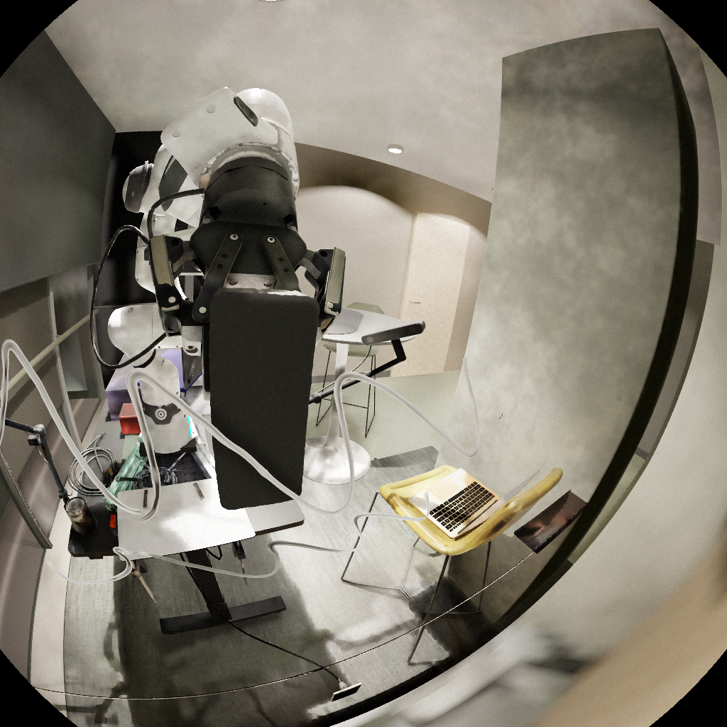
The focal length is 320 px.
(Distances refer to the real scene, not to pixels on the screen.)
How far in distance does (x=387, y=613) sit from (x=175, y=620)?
3.194ft

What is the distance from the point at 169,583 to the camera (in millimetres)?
1089

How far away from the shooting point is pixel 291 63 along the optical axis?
1141 mm

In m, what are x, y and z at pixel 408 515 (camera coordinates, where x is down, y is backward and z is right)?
(0.465, -0.892, 0.138)

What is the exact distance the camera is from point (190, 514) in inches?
22.46

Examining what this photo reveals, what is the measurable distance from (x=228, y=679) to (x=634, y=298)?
1.964 metres

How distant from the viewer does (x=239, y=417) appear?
0.149m

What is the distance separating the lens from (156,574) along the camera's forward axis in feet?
3.653

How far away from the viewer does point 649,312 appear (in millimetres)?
639

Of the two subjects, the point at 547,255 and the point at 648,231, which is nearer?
the point at 648,231

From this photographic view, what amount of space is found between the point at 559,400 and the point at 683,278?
68.3 centimetres

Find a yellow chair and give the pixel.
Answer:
(534, 493)

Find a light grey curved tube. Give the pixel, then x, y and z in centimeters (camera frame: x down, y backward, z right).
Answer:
(96, 481), at (6.2, -11.8, -14.1)

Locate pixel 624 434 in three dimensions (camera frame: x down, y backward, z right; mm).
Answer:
(216, -722, 791)

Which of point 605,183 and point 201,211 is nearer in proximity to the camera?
point 201,211

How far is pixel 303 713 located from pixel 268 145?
5.169 ft

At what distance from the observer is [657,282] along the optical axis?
0.602 meters

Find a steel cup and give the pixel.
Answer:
[80,512]

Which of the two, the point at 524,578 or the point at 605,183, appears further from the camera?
the point at 524,578

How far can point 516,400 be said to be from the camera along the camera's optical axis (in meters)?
1.098
